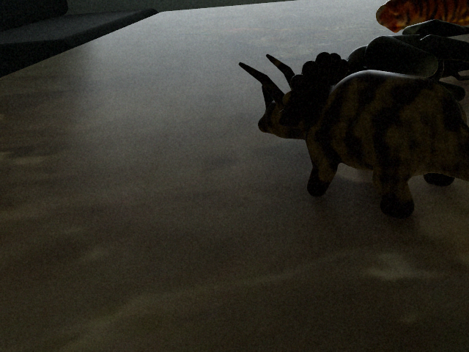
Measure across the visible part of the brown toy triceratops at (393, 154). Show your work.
Actual size ~ 4.9 cm
Edges: (380, 206), (414, 76)
Size in the image = sqrt((414 - 380)**2 + (206 - 76)**2) = 134 px
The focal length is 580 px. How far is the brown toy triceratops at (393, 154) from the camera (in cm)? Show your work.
Distance from the camera = focal length * actual size / size in the image = 580 * 4.9 / 134 = 21.2 cm
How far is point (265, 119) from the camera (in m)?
0.259
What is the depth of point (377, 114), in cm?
20.6
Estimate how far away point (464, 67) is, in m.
0.382
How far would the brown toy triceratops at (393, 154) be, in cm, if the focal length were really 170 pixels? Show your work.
Distance from the camera = focal length * actual size / size in the image = 170 * 4.9 / 134 = 6.2 cm
